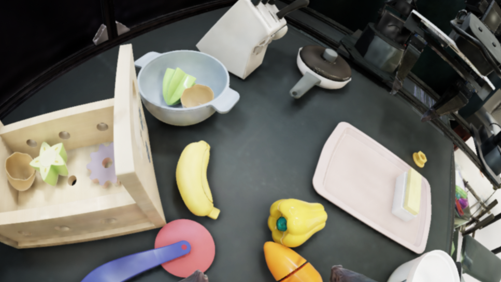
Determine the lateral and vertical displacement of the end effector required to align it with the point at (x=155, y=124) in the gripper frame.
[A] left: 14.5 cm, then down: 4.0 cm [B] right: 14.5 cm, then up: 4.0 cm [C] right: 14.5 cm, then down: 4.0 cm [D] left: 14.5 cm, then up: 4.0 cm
[D] left: 14.5 cm, then up: 4.0 cm

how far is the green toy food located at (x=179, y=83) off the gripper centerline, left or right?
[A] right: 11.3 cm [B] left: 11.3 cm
[B] left: 11.3 cm

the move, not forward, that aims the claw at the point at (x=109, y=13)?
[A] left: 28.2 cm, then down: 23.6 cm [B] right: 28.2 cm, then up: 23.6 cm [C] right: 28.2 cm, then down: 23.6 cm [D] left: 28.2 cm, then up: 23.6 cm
[D] left: 28.2 cm, then up: 23.6 cm

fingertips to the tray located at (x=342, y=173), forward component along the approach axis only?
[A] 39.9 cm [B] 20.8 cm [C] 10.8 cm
[B] 20.8 cm

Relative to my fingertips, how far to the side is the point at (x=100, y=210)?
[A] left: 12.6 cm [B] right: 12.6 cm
[A] left: 12.6 cm

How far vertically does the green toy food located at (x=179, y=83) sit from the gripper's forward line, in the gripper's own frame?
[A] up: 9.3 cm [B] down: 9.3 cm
[A] up: 9.3 cm

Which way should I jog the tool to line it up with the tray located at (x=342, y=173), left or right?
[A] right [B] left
[A] right

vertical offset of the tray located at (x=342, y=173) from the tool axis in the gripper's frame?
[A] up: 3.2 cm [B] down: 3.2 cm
[B] down: 3.2 cm

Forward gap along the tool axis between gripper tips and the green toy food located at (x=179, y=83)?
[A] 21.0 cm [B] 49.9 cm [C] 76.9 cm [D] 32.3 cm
[A] 21.0 cm

